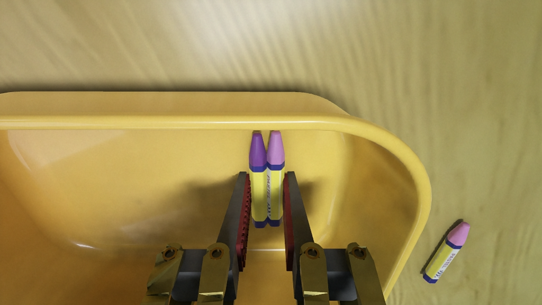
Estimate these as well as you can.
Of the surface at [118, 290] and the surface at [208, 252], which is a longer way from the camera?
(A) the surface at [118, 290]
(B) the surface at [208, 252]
A
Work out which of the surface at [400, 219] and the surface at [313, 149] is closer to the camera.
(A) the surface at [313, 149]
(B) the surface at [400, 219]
B
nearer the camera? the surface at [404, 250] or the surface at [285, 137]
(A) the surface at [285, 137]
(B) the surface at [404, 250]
B
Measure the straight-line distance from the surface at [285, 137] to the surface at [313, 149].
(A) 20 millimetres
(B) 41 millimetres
A
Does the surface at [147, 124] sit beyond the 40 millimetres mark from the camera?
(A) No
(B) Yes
B
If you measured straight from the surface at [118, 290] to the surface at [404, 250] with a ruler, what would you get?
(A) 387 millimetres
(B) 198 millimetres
B
